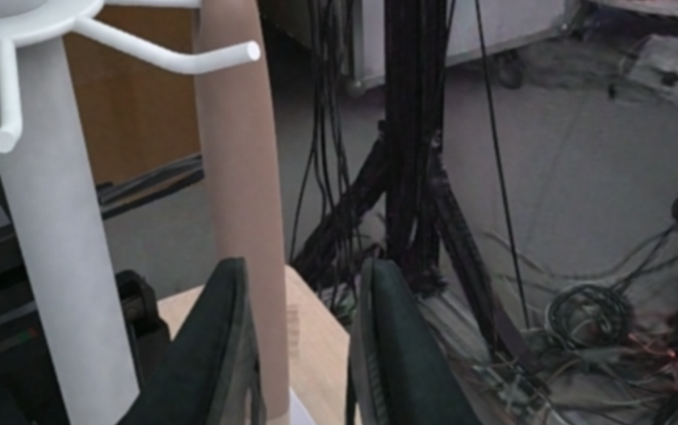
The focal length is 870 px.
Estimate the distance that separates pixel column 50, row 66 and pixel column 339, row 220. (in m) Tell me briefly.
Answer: About 1.4 meters.
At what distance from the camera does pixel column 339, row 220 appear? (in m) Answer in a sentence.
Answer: The camera is 1.6 meters from pixel column 339, row 220.
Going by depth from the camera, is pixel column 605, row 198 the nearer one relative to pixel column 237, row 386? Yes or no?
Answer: no
